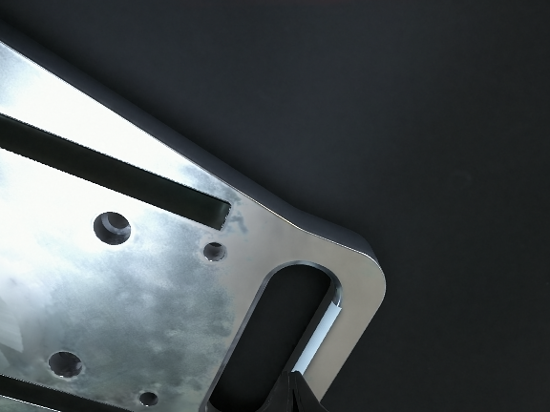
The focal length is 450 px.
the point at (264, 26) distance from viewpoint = 16.2 cm.
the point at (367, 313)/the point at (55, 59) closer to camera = The point at (55, 59).
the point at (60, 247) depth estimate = 17.1 cm.
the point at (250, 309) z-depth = 18.5 cm.
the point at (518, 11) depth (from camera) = 16.4 cm.
